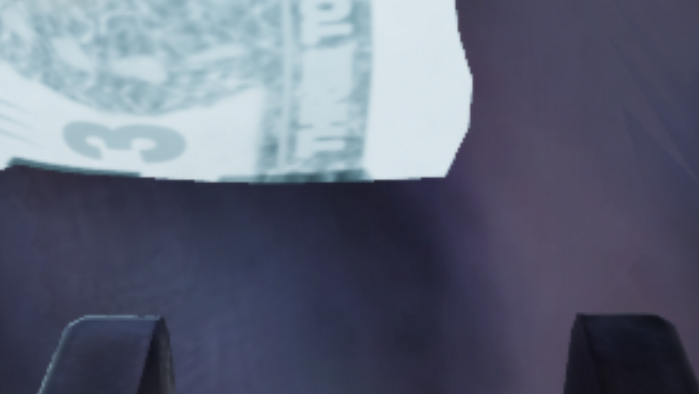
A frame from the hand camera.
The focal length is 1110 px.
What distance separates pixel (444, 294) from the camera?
It's 12.0 centimetres away.
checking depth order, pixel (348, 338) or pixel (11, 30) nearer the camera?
Pretty sure it's pixel (11, 30).
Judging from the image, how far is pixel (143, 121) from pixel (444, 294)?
The distance is about 4.0 centimetres.
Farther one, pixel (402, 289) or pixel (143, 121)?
Pixel (402, 289) is further away.
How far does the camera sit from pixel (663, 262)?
Its depth is about 11.0 centimetres.
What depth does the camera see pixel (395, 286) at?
12.3 centimetres or so.
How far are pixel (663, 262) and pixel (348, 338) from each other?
I get 3.8 centimetres.
